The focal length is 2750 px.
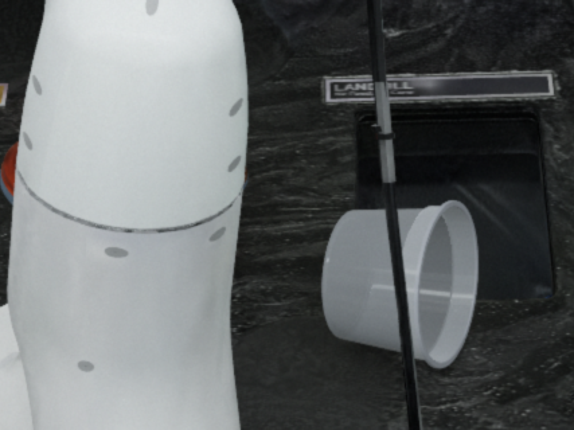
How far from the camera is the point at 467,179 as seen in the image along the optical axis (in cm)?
228.3

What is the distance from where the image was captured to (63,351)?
1.33 metres

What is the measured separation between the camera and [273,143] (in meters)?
2.14

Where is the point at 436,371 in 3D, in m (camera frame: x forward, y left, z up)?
(1.920, -0.104, -0.109)

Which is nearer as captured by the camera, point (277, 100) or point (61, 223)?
point (61, 223)

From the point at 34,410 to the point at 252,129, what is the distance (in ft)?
2.72

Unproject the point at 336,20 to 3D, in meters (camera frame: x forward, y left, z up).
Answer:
(2.270, -0.041, 0.160)

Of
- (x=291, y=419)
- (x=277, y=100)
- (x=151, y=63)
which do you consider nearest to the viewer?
(x=151, y=63)

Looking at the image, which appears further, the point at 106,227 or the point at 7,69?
the point at 7,69

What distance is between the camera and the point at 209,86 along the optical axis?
1.26 metres

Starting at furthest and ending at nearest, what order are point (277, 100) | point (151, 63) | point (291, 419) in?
point (277, 100), point (291, 419), point (151, 63)

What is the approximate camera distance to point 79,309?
1311mm

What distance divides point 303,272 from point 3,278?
8.67 inches

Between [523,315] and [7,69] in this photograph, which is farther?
[7,69]

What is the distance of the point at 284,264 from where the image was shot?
79.55 inches

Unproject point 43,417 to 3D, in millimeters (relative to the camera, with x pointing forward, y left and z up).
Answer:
(1344, 119, -99)

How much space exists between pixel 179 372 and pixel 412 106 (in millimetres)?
865

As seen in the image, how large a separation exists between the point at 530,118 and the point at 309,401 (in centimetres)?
38.5

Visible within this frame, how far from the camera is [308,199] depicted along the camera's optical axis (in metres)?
2.08

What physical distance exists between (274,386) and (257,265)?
0.14 meters

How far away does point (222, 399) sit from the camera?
1.36 m

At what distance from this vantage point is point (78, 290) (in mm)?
1306

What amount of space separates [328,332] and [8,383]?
55.5 centimetres
